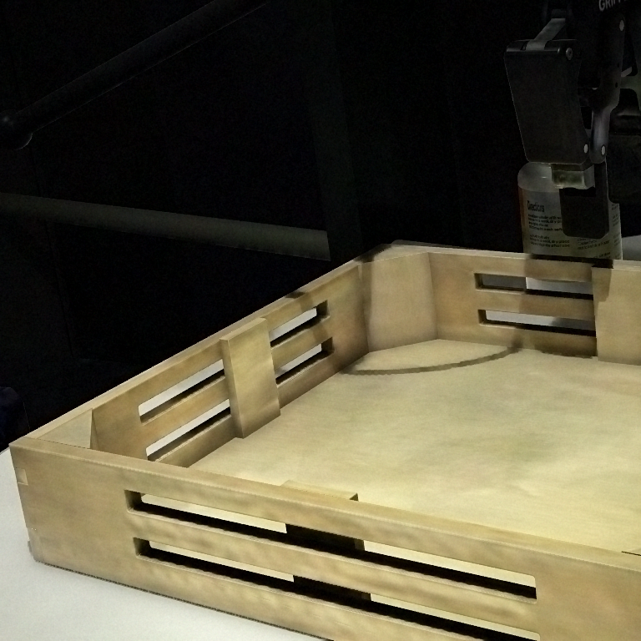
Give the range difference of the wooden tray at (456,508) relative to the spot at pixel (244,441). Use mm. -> -95 mm
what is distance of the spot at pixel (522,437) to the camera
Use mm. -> 645 mm
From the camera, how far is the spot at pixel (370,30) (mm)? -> 1583 mm
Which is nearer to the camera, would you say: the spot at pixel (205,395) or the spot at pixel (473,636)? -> The spot at pixel (473,636)
